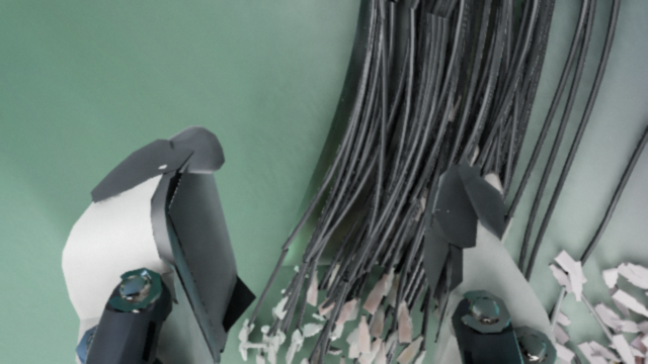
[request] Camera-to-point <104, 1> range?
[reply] 24.9 cm
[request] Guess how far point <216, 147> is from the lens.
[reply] 9.8 cm
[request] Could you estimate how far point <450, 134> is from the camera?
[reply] 23.3 cm
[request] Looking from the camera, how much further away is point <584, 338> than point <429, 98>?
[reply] 11.3 cm
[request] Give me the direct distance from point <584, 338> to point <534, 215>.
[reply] 12.0 cm
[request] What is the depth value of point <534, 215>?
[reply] 27.2 cm
